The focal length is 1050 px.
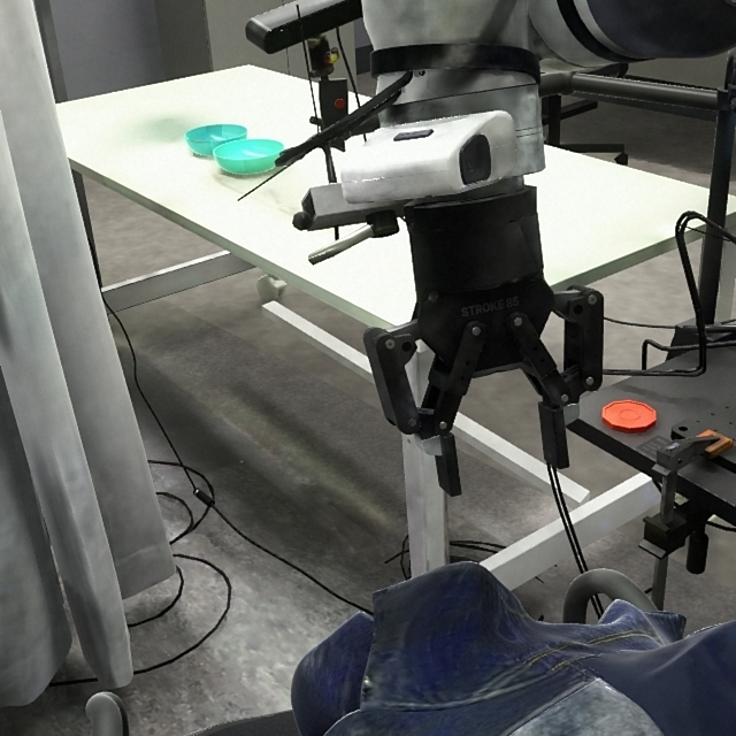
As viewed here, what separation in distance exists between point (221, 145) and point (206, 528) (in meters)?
0.84

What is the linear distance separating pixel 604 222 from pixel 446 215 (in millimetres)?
1340

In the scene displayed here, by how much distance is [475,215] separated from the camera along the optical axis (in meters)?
0.56

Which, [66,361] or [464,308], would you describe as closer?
[464,308]

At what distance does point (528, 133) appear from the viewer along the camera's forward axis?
1.814 ft

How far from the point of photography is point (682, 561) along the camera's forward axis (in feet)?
7.09

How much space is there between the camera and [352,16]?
119.5 centimetres

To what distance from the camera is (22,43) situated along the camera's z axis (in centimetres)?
148.8

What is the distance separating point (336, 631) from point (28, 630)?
1247mm

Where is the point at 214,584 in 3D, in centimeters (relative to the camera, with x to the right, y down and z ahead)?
(-31.7, 44.7, 217.4)

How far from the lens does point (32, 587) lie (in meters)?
1.71

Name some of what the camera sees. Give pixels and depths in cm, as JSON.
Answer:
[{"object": "orange cap", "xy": [625, 421], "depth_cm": 123.2}, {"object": "teal bowl", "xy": [239, 156], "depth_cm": 227.1}]

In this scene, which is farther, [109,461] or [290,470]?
[290,470]

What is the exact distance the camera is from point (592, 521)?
2.00 meters

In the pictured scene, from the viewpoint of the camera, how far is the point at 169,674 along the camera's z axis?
195.3cm

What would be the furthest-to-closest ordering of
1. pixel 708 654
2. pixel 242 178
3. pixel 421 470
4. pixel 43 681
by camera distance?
pixel 242 178
pixel 43 681
pixel 421 470
pixel 708 654

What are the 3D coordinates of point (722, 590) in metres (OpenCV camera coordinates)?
(0.699, 0.438, 2.076)

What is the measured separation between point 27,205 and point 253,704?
94.5 cm
